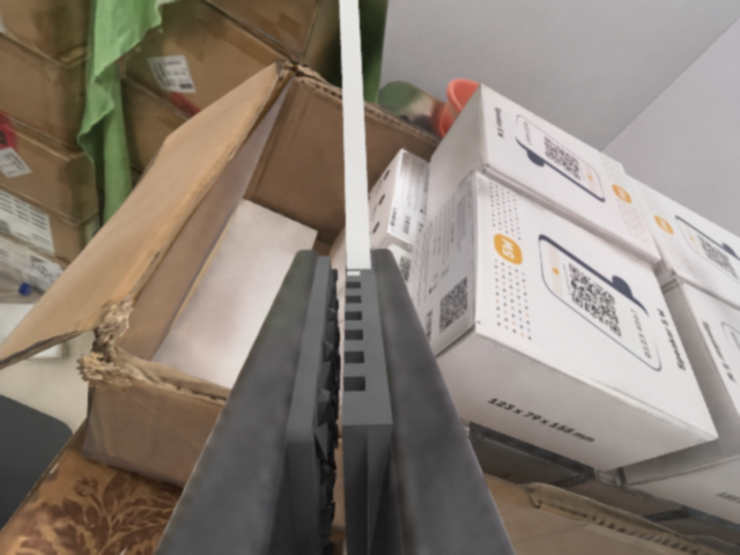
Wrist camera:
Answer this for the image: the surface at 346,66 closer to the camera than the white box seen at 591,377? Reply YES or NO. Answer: YES.
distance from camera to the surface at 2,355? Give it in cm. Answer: 23.0
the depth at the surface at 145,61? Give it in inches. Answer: 26.8
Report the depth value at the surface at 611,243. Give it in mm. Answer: 311
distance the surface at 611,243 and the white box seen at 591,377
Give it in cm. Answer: 14.2
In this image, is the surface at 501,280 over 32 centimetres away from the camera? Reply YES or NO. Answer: NO.
